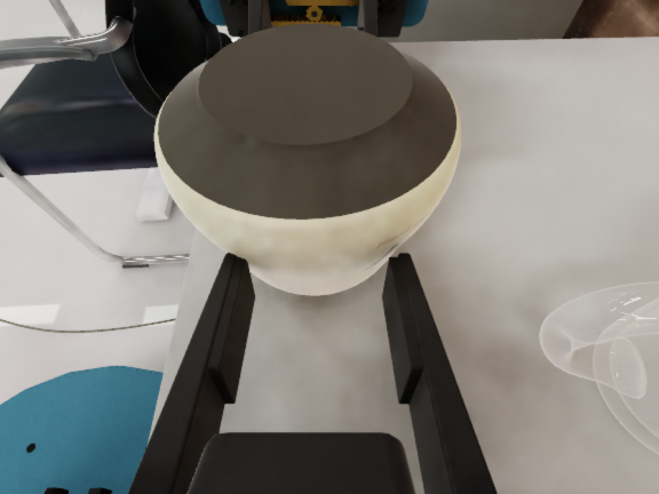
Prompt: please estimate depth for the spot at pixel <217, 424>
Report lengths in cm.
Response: 9.3 centimetres

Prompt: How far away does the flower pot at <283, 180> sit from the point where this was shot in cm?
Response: 9.3 centimetres

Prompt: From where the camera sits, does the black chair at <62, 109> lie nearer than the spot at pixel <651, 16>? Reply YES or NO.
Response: NO

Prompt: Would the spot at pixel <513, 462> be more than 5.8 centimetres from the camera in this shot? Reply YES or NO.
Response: YES

